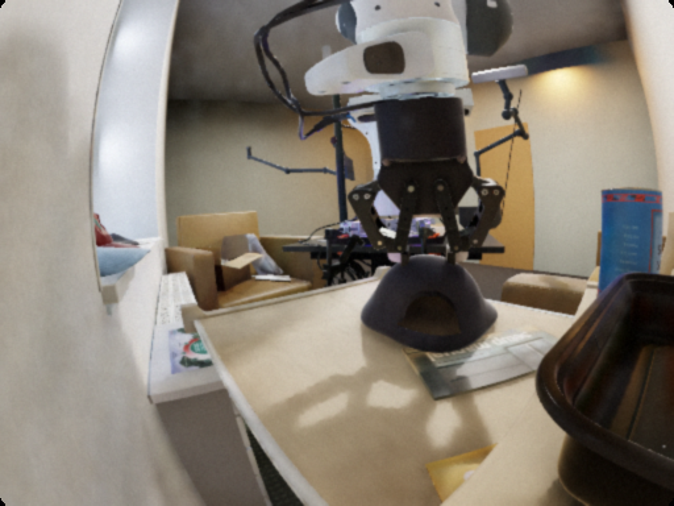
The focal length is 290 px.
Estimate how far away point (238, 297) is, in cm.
137.2
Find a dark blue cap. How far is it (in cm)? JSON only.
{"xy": [435, 276], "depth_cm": 23.6}
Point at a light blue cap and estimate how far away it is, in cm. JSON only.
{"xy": [113, 257], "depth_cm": 25.1}
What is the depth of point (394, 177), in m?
0.232
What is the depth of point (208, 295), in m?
1.221
